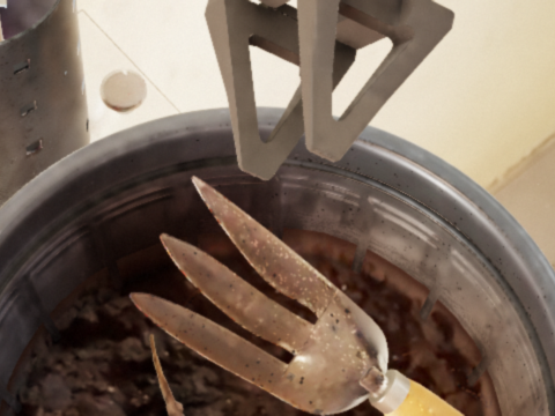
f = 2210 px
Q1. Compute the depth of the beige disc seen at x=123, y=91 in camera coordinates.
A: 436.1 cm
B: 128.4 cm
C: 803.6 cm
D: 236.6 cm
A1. B

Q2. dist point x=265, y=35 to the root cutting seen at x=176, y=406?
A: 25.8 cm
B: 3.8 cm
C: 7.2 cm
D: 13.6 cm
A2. A

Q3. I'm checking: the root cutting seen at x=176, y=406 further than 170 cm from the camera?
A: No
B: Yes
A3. A

